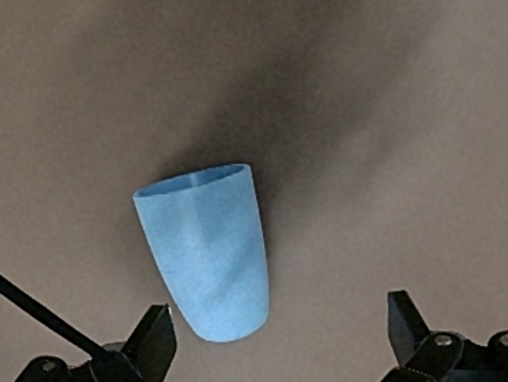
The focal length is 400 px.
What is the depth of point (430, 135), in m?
0.303
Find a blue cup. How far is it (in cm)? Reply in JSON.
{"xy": [231, 268], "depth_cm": 23.0}
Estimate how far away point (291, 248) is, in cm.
29.9
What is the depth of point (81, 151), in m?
0.291
